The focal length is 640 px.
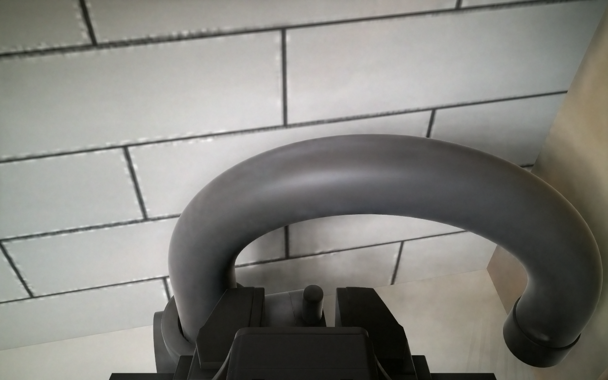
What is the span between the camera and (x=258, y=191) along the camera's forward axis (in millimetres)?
156

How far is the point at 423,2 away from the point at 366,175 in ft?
0.188

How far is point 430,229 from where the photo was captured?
0.860ft

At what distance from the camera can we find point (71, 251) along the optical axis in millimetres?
228

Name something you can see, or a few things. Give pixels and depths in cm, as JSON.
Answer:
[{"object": "tap spout", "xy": [573, 277], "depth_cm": 16.6}, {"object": "tap lever", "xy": [305, 305], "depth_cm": 22.1}]

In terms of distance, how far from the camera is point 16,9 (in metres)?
0.154

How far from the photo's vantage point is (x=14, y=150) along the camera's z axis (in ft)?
0.616

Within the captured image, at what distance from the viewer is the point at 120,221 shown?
221mm

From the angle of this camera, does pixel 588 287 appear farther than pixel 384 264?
No

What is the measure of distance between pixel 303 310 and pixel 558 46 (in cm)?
12.0

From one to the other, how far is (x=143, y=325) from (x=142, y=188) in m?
0.090

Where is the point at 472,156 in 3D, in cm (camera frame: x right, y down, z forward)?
(4.0, -0.8, 15.1)

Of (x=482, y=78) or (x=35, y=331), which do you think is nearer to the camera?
(x=482, y=78)

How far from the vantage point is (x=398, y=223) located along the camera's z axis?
0.254 m

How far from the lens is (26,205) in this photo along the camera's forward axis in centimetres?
20.6

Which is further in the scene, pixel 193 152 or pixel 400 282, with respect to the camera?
pixel 400 282

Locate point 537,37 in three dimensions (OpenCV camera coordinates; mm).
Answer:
(70, -46, 192)

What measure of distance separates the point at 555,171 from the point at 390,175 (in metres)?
0.106
